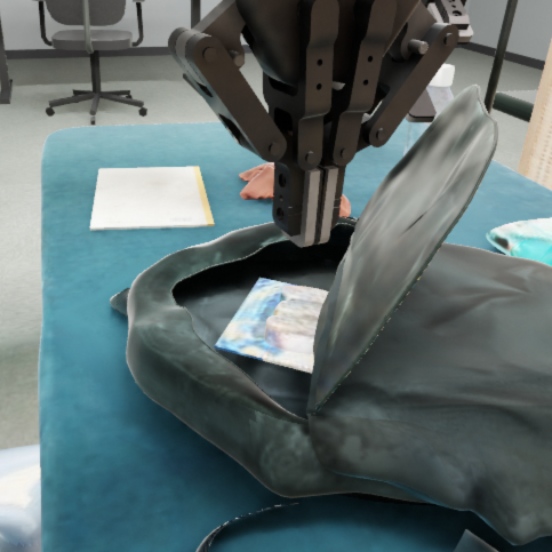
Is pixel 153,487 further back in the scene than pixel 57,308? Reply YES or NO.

NO

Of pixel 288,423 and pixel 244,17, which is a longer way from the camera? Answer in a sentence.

Pixel 288,423 is further away.

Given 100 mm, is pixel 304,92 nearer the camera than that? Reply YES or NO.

NO

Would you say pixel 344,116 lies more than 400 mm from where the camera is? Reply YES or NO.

NO

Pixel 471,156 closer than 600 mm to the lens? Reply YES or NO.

YES

